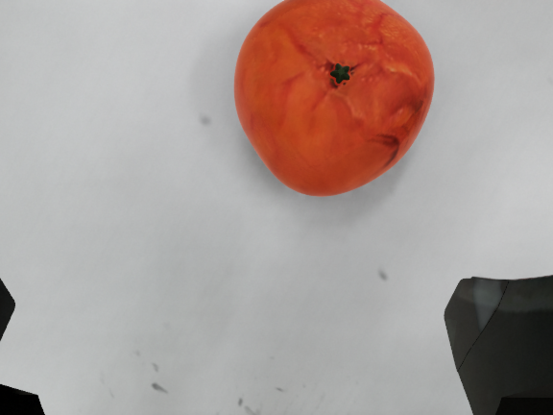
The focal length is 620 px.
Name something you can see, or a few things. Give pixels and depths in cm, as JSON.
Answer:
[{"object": "red-orange fruit", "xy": [350, 125], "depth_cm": 18.1}]

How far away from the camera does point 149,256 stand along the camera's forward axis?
0.830 feet

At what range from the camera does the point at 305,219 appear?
0.25 m

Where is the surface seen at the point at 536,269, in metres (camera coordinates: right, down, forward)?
(0.104, 0.025, 0.250)

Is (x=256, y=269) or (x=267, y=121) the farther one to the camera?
(x=256, y=269)

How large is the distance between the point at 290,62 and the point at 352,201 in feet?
0.27

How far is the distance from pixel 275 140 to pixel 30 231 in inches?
4.76

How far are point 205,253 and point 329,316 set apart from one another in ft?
0.18

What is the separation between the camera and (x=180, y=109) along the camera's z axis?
0.815ft

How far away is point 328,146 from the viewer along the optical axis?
18.5 cm

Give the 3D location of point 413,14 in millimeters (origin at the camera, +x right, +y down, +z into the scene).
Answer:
(54, -75, 244)

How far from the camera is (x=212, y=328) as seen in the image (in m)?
0.26

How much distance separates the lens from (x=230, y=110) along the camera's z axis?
0.25 m

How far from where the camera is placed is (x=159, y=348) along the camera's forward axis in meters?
0.26

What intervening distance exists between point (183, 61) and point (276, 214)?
71 millimetres

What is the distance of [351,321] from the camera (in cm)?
25.3

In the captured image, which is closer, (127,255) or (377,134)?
(377,134)
